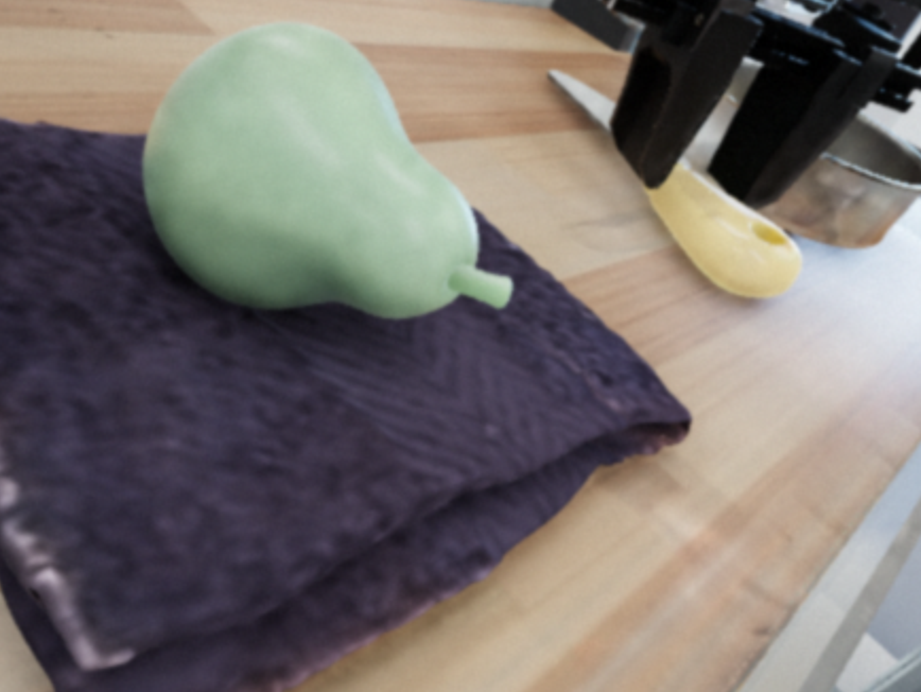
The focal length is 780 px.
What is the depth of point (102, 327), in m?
0.104
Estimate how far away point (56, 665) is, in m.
0.077
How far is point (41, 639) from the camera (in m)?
0.077
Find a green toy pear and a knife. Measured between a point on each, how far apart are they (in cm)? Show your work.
Green toy pear: at (251, 141), depth ≈ 9.7 cm
Knife: at (714, 245), depth ≈ 20.0 cm
Offset across the image ≈ 9.4 cm
Depth offset = 20.0 - 9.7 = 10.3 cm
Straight-line distance = √(offset across the image² + depth offset²) = √(9.4² + 10.3²) = 13.9 cm
